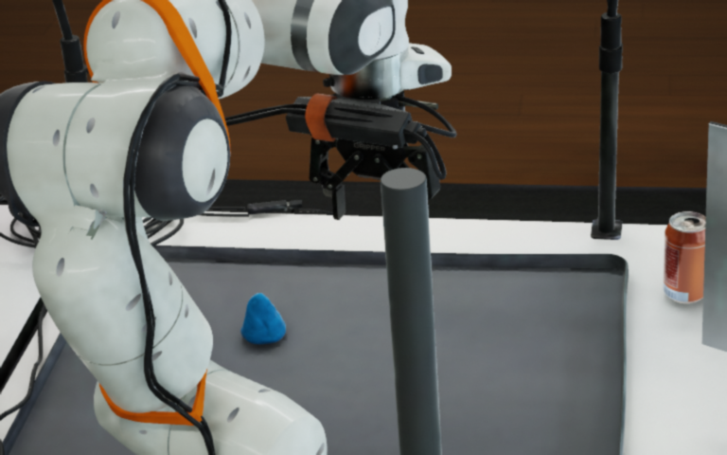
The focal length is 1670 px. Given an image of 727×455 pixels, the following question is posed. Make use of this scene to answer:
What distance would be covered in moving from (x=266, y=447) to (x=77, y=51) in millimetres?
1101

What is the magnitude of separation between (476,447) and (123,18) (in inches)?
36.57

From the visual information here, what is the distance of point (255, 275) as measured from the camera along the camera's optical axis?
252.0 cm

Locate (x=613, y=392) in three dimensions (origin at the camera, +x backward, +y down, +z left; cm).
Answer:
(-221.2, 21.9, -33.2)

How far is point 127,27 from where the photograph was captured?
55.08 inches

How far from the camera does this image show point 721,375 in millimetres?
2234

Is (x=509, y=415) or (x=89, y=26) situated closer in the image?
(x=89, y=26)

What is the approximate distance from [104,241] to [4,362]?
1.046 meters

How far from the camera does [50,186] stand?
1.378 m

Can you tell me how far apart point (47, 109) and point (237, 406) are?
338 millimetres

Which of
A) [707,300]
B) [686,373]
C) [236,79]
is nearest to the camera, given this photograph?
[236,79]

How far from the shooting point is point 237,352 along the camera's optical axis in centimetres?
235.1

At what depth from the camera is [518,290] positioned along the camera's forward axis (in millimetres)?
2437

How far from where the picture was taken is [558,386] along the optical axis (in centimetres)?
223.3

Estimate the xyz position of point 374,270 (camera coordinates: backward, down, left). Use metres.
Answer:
(-2.509, 0.065, -0.016)

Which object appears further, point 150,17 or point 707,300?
point 707,300

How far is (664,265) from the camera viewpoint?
7.798 feet

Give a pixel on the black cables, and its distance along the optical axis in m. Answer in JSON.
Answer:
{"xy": [40, 351], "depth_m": 2.377}
